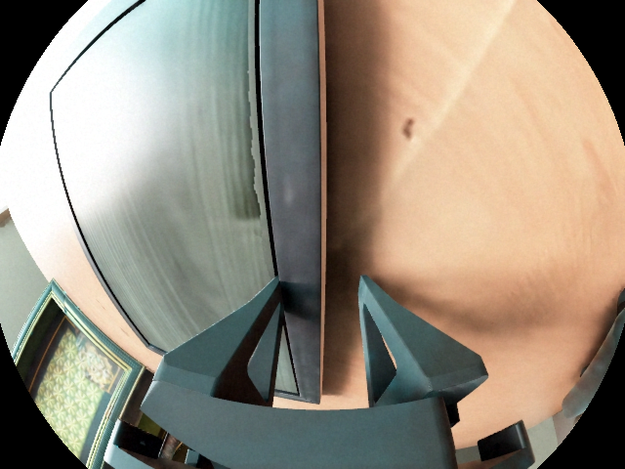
**In terms of distance from the camera, by what margin does the spot at pixel (x=354, y=406) exceed the spot at pixel (x=492, y=375)? In inches, please.**
2.7 inches.

**For the log: distance between the spot at pixel (x=503, y=217) and the spot at pixel (x=541, y=166)? In inches, please.**
1.4 inches.

**Tell me how far into the scene the spot at pixel (x=541, y=166) sits, measured from the camera. In inches, please.**
2.6 inches.

**Which has the larger depth value, the spot at pixel (x=457, y=202) or the spot at pixel (x=254, y=287)?**
The spot at pixel (x=254, y=287).

**Is the spot at pixel (x=296, y=56) or is the spot at pixel (x=503, y=217) the farther one from the camera?**
The spot at pixel (x=503, y=217).

**The spot at pixel (x=296, y=56) to the spot at pixel (x=354, y=406), how far? In inches, please.**
13.3 inches.

**Please give distance of the spot at pixel (x=492, y=375) from the spot at pixel (x=254, y=287). In inches, please.**
10.9 inches.

